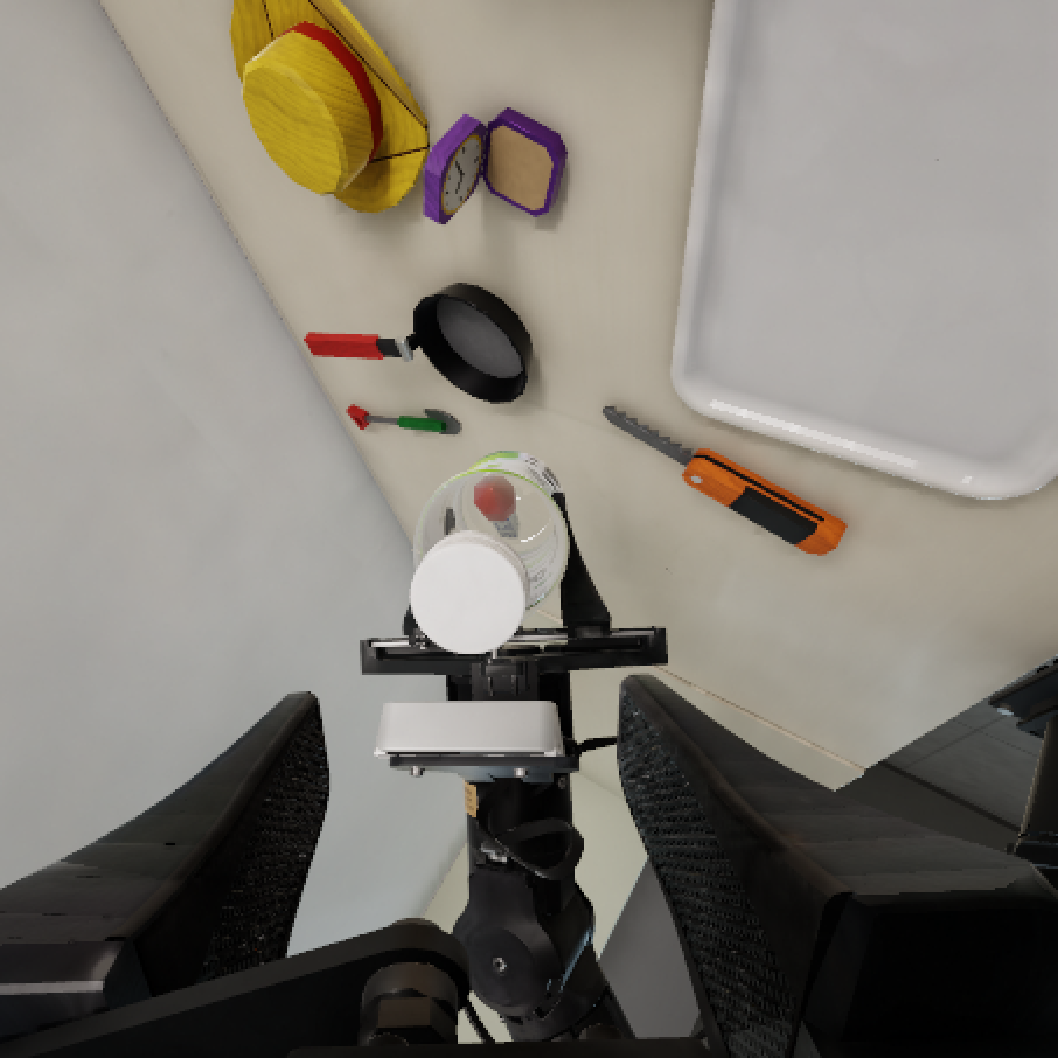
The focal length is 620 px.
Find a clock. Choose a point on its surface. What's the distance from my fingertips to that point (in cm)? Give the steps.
Where the fingertips would meet: at (472, 725), depth ≈ 12.6 cm
Clock: at (507, 164), depth ≈ 33.6 cm
Forward = object depth − fingertip depth = 33.6 − 12.6 = 21.0 cm
Right of the fingertips ≈ 2.3 cm
Down from the fingertips ≈ -25.0 cm
Total distance = √(forward² + right² + down²) = √(21.0² + 2.3² + (-25.0)²) = 32.7 cm
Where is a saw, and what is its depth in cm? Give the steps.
Position in the image: (795, 517)
Edge pixels: (602, 410), (838, 544)
Apparent size = √((838 − 602)² + (544 − 410)²) = 271 px
True size ≈ 18.5 cm
Distance from the camera = focal length × true size / apparent size = 620 × 18.5 / 271 = 42.3 cm
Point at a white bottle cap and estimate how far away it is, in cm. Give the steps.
Position in the image: (479, 608)
Edge pixels: (470, 534), (470, 653)
Apparent size = 653 − 534 = 119 px
True size ≈ 4.1 cm
Distance from the camera = focal length × true size / apparent size = 620 × 4.1 / 119 = 21.4 cm
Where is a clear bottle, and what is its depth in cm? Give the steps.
Position in the image: (526, 524)
Edge pixels: (434, 493), (567, 556)
Apparent size = √((567 − 434)² + (556 − 493)²) = 147 px
True size ≈ 6.2 cm
Distance from the camera = focal length × true size / apparent size = 620 × 6.2 / 147 = 26.1 cm
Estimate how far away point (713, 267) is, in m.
0.322
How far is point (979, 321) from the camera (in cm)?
27.5
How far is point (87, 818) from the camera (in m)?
0.701
